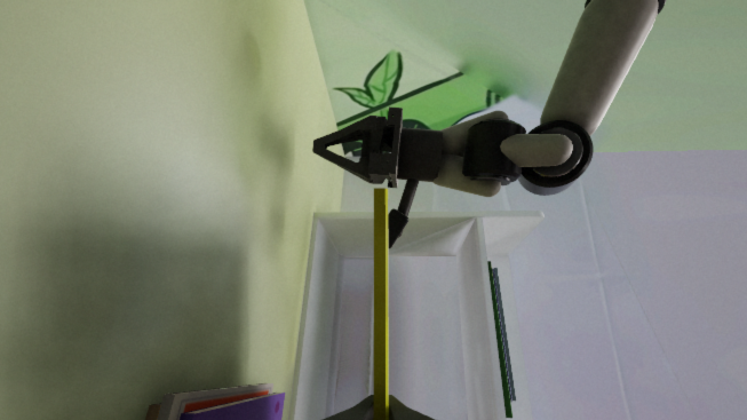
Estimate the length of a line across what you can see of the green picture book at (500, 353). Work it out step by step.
Real size ≈ 21.4 cm
Endpoints: (488, 261), (509, 417)
Size in the image = sqrt((509 - 488)^2 + (417 - 261)^2) = 157 px
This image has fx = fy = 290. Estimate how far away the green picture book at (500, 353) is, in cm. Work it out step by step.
Distance = focal length * real size / size in the image = 290 * 21.4 / 157 = 39.5 cm
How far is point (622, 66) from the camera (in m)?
0.260
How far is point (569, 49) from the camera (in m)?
0.283
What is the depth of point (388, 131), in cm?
33.2
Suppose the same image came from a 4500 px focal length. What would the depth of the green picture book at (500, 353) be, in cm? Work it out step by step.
Distance = focal length * real size / size in the image = 4500 * 21.4 / 157 = 613.4 cm
